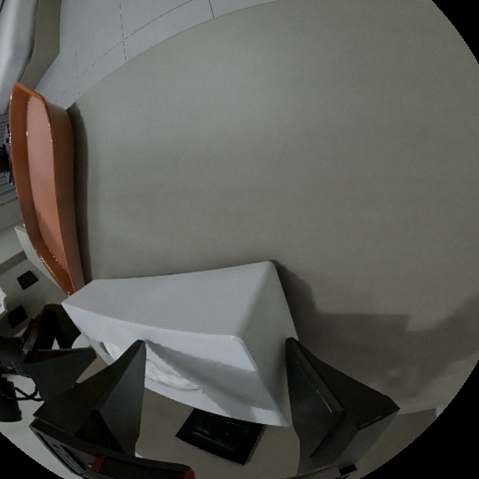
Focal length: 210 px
Prompt: In the wrist camera image, what side-to-side and up-down translation aligns the tool tip with the black wall socket at pixel (250, 439)?
Response: 5.5 cm to the right, 25.3 cm down

Prompt: pointing at the spot at (117, 76): required horizontal and vertical move
Response: 7.6 cm to the left, 19.6 cm up

Prompt: What's the left/right, up/down, in/out move that gets the jaws onto the orange tray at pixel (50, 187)?
Response: 24.8 cm to the left, 13.1 cm up, 14.0 cm forward

Prompt: How far ahead, along the approach direction, is the black wall socket at pixel (250, 439) from the gripper fingers?
Response: 7.6 cm

Prompt: how far r the fingers from the spot at (148, 292)
Response: 7.2 cm

